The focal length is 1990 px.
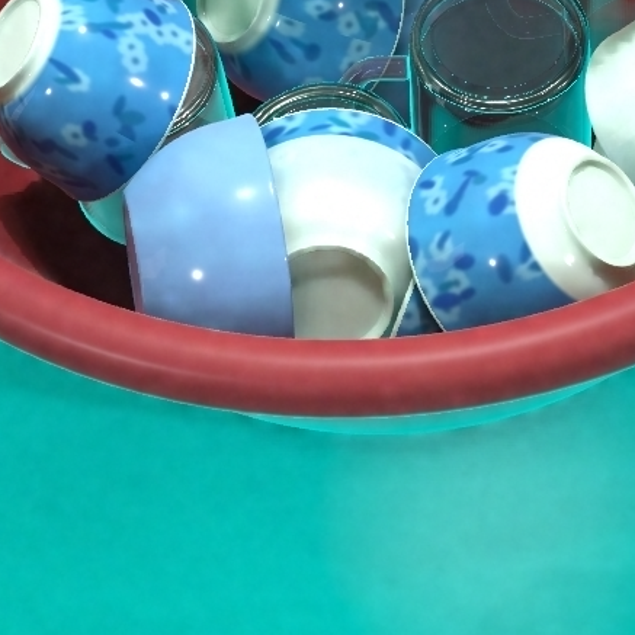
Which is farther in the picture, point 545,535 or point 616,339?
point 545,535

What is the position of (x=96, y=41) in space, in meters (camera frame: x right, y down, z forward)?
(-0.074, -0.092, 0.664)

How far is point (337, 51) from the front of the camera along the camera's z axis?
0.71 meters

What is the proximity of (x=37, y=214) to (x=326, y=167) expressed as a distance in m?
0.16

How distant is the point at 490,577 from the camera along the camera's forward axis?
2.208ft

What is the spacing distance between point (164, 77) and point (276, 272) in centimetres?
8.8

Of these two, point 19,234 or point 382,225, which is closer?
point 382,225

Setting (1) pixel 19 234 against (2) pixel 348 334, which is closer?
(2) pixel 348 334

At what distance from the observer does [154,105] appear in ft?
2.21

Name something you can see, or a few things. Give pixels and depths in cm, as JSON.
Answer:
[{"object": "small blue patterned bowl", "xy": [85, 63], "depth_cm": 66.3}]

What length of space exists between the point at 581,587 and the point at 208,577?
0.13 meters

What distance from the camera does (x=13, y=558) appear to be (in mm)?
693

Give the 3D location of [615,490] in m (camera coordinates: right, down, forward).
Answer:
(0.102, 0.059, 0.684)

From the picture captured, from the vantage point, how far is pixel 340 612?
67.2 centimetres

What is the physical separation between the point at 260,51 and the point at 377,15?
4.4 cm

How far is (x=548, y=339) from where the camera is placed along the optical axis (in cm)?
54.1

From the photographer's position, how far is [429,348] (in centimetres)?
54.3

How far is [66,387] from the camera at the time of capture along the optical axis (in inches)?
28.48
